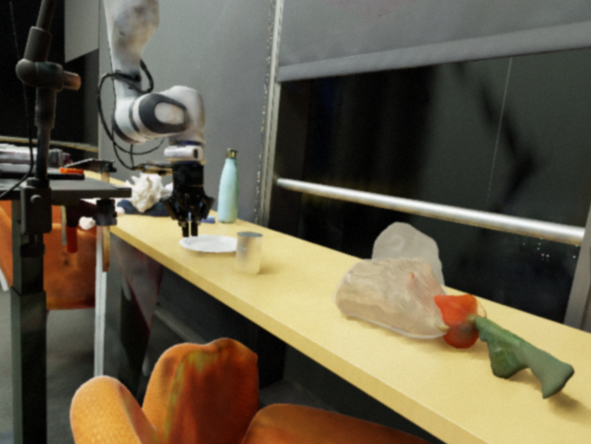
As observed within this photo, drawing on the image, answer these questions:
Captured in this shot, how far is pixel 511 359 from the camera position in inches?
18.73

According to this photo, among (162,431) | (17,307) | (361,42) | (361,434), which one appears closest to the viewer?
(162,431)

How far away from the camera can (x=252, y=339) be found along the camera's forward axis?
4.954 ft

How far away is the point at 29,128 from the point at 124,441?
502mm

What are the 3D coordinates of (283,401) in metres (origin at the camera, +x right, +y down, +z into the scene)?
(-0.047, 0.724, 1.492)

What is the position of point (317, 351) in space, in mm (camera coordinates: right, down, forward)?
(31, 187, 530)

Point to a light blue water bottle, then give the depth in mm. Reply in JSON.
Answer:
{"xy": [229, 200], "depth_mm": 1305}

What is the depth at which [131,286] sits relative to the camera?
4.212ft

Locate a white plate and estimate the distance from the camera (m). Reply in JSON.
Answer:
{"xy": [216, 241], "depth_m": 1.040}

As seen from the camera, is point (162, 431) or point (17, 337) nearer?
point (162, 431)

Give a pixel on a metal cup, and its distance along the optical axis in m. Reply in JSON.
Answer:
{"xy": [248, 245], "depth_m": 0.780}

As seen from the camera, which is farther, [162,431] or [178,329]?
[178,329]

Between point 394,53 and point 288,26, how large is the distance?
1.541ft

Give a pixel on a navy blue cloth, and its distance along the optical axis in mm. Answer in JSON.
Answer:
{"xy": [126, 204], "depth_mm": 1296}

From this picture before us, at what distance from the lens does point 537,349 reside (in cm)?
45.3

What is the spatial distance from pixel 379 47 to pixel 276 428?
978mm

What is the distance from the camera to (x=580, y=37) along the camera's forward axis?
26.73 inches

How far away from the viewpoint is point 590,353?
579 mm

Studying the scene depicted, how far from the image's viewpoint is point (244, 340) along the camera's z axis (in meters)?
1.554

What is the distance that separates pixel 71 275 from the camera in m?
1.344

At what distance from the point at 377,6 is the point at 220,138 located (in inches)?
33.55

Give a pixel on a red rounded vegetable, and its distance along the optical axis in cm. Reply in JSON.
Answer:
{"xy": [465, 328], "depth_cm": 52.4}
